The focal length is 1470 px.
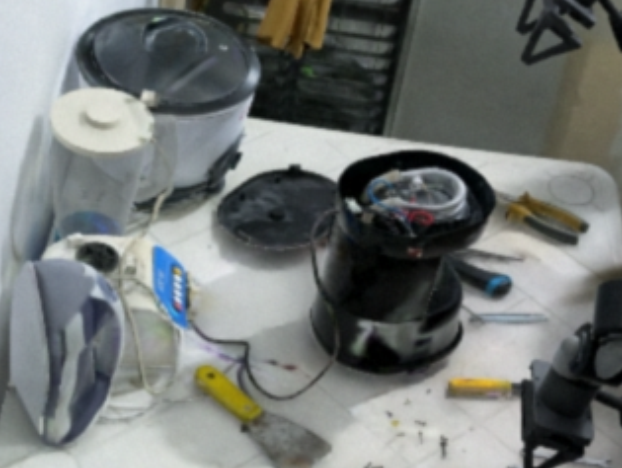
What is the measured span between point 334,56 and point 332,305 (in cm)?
146.3

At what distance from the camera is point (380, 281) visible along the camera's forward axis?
5.813ft

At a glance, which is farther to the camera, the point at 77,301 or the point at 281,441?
the point at 281,441

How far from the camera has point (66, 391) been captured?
65.10 inches

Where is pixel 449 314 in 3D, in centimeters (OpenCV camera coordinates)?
(17.4, 10.2, 186.3)

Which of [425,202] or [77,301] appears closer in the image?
[77,301]

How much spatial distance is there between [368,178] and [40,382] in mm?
487

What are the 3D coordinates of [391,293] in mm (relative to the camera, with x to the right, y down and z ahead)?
(98, 71, 1785)

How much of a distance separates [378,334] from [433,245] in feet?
0.505

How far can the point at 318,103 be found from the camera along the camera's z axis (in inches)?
128.27

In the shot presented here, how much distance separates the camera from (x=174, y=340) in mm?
1763

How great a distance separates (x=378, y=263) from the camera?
175.5 centimetres

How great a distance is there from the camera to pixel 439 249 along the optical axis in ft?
5.743

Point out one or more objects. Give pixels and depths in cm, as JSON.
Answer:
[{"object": "disassembled black appliance", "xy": [409, 232], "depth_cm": 174.1}, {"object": "yellow putty knife", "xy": [279, 443], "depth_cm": 175.5}, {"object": "black rack", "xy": [342, 91], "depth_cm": 325.1}, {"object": "clear blender jug", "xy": [115, 184], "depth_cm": 182.2}]

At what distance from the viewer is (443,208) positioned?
1.763 metres

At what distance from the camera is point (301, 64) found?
10.294 ft

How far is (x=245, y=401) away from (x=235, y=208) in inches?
15.11

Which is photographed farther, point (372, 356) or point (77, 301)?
point (372, 356)
